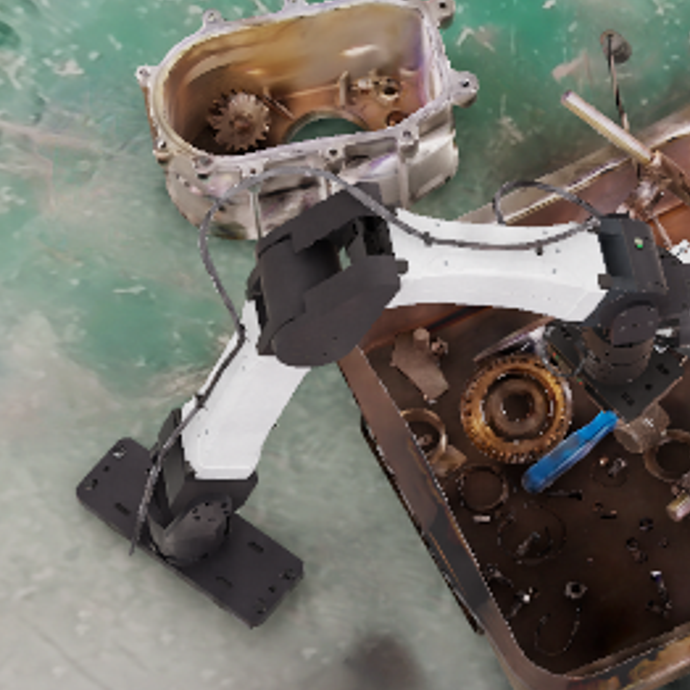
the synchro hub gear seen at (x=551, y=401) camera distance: 3.39m
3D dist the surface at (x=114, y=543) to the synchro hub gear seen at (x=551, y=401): 0.38m
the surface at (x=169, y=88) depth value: 3.49m
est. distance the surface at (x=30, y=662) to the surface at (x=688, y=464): 0.57m
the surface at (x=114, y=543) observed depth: 3.40m
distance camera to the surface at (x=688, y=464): 3.40m
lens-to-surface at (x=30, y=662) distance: 3.35m
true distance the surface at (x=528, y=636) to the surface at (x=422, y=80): 0.53m
